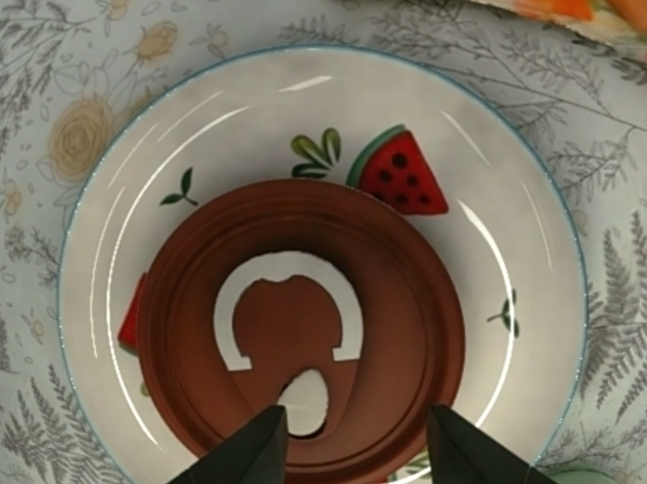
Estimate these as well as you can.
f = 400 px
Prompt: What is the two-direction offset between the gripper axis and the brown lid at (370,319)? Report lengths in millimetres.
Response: 5 right, 14 up

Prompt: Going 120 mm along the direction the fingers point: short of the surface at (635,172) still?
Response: No.

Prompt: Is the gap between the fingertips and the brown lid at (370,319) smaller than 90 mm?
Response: Yes.

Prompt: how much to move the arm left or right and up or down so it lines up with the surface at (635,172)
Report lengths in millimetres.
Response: 127 right, 70 up

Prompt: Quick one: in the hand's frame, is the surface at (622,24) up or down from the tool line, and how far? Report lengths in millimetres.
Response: 139 up

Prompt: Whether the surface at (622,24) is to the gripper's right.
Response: Yes.

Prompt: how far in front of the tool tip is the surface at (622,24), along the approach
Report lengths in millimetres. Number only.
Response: 65

